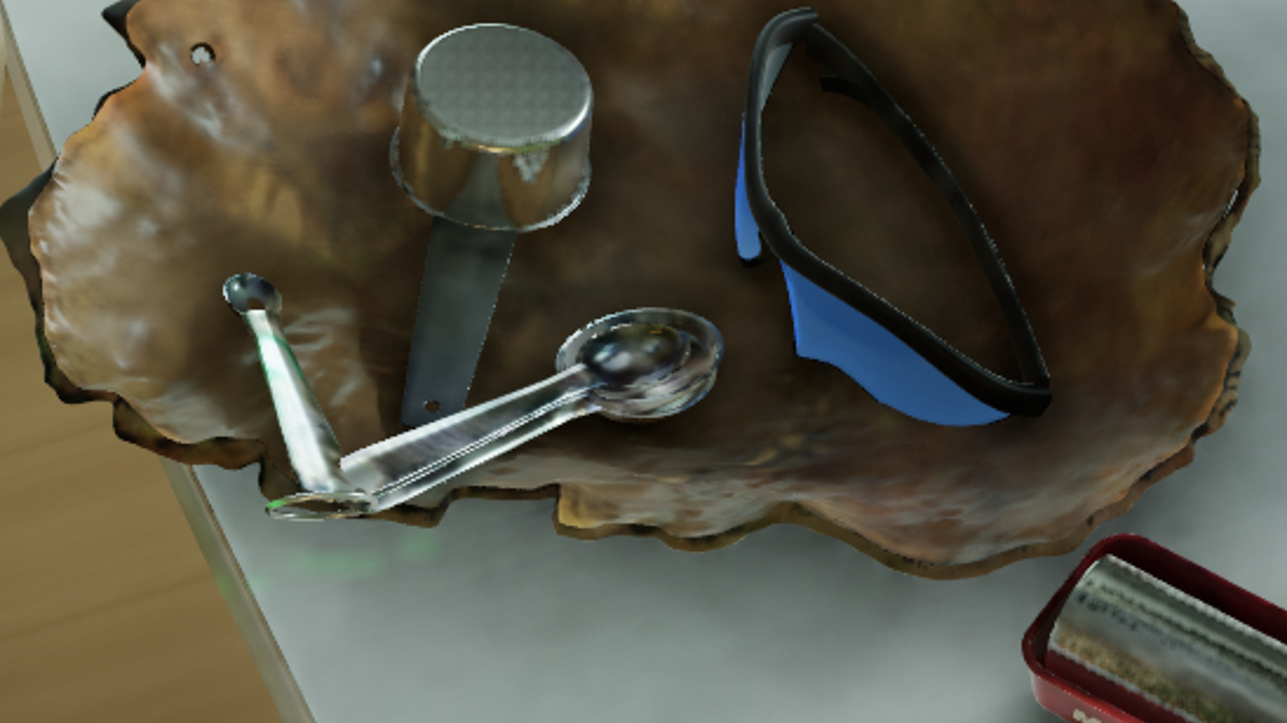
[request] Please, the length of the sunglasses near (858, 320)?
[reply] I make the sunglasses near (858, 320) about 0.11 m.
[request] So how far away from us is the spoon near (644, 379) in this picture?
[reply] The camera is 1.26 m from the spoon near (644, 379).
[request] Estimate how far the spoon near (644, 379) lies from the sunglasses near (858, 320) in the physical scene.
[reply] 0.06 m
